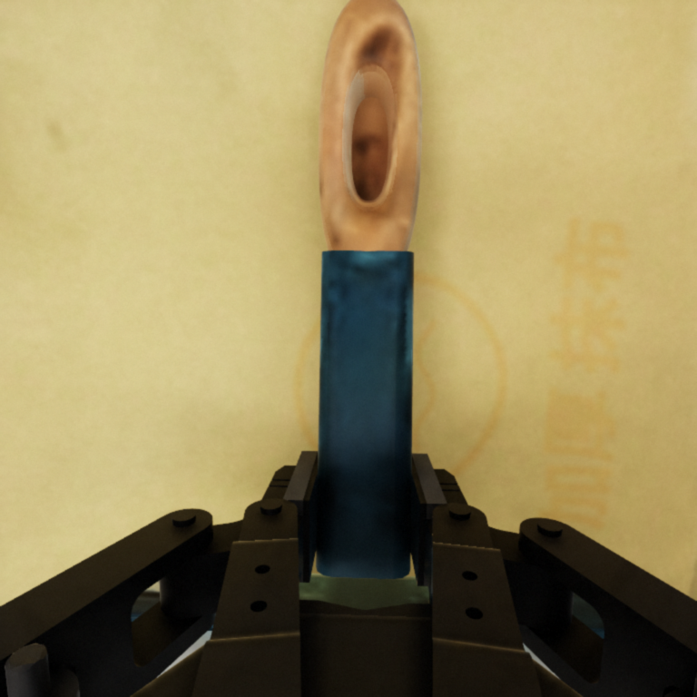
1. Which one is closer up, the lint roller at (381, 303) or point (512, 522)?
lint roller at (381, 303)
2. How far off is point (617, 37) from whoever took this picture? Use millimetres. Digits only.
144
3. Given 290 mm, is point (517, 422) nearer the camera than that? Answer yes or no.
Yes
